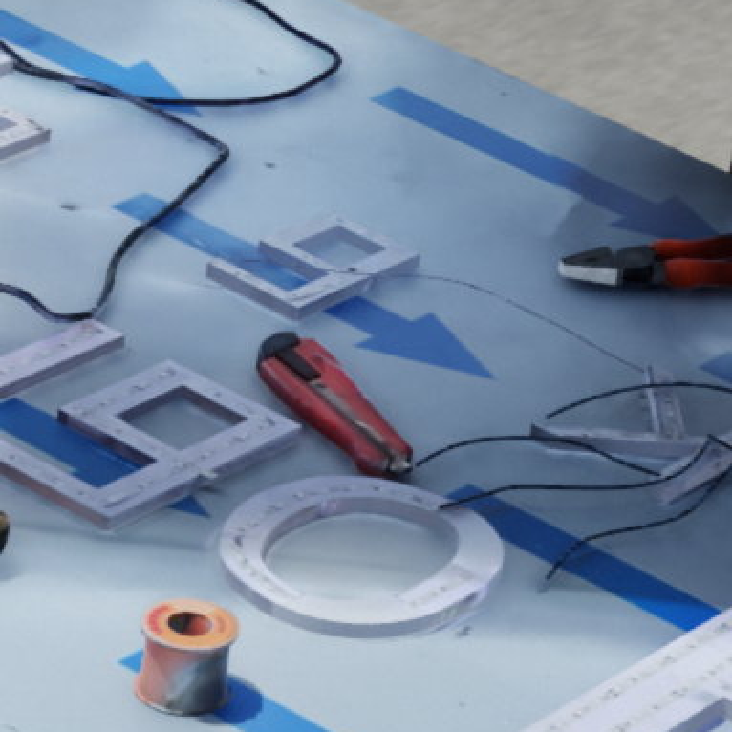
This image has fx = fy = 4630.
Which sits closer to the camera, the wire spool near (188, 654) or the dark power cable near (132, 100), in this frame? the wire spool
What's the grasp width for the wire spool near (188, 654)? 4 cm
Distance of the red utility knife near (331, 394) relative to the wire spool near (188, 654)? 32 cm
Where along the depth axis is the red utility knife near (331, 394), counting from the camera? 248 cm
